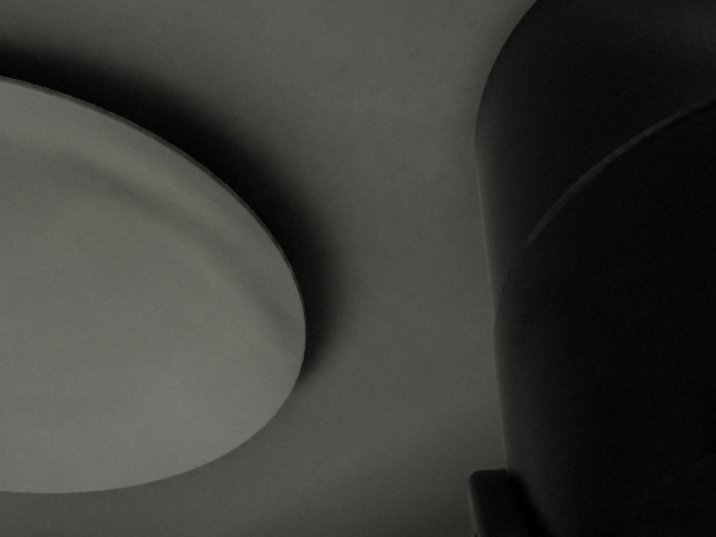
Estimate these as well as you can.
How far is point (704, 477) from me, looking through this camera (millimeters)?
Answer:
around 114 mm
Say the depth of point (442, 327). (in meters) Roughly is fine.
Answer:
around 0.26 m
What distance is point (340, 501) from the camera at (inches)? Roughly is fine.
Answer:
around 13 in
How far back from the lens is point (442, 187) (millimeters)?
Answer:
around 221 mm
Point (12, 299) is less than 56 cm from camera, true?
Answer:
yes
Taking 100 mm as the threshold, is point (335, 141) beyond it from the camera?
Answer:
yes
